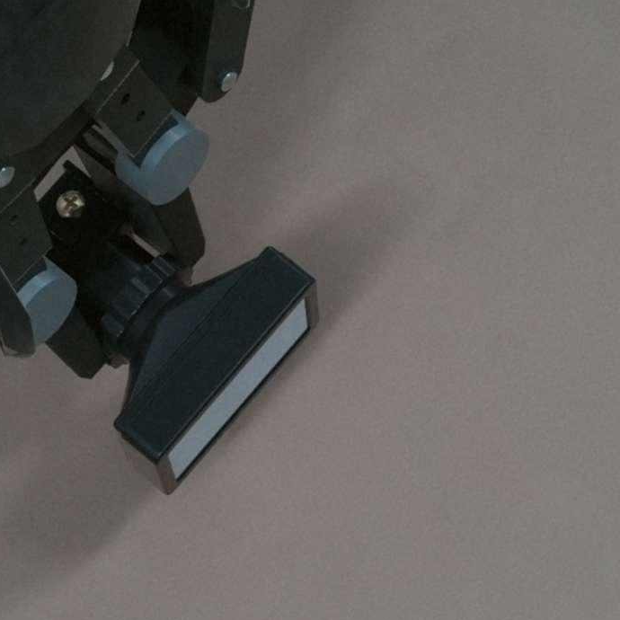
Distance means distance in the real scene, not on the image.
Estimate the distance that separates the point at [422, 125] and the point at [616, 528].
About 10.4 cm.
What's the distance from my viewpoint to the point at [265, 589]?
About 61.5 cm.
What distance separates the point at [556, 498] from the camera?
About 62.3 cm.
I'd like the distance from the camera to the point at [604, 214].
About 63.9 cm.
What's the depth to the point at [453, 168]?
About 64.0 cm.
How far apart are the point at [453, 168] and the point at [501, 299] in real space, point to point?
About 3.3 cm.
